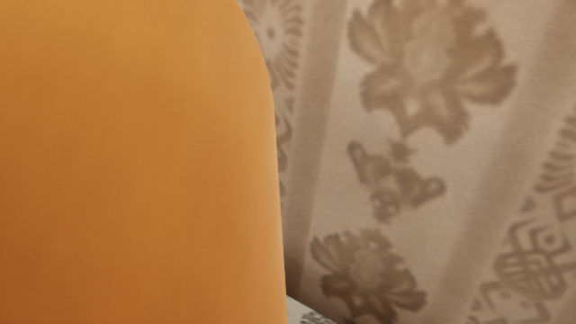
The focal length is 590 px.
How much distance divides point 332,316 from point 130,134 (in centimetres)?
32.9

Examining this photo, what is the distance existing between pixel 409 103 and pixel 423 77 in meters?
0.014

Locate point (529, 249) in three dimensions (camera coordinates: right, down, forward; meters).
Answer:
(0.103, 0.038, 0.250)

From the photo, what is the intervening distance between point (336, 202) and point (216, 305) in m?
0.261

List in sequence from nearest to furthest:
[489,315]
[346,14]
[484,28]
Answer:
[484,28], [346,14], [489,315]

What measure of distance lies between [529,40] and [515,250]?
9.7cm

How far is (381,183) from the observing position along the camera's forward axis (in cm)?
27.3

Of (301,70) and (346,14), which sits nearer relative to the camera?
(346,14)

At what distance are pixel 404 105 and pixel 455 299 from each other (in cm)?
10.8

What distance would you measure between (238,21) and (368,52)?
17.7cm

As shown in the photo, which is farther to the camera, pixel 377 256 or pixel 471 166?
pixel 377 256

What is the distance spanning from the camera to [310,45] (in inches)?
9.91

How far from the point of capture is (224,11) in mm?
64

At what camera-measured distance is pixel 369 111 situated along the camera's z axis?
25.4 cm

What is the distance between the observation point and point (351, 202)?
0.290 metres

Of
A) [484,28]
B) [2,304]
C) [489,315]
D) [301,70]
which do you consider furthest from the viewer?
[489,315]

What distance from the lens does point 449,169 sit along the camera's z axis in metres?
0.249

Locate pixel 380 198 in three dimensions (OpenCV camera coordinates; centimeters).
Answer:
(4.4, 1.7, 27.9)

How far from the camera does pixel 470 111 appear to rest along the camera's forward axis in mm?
229

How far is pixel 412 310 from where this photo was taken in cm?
31.0

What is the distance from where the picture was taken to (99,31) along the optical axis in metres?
0.041

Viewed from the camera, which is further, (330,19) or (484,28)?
(330,19)

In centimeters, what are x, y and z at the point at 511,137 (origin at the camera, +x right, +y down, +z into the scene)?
(8.6, -1.0, 22.6)
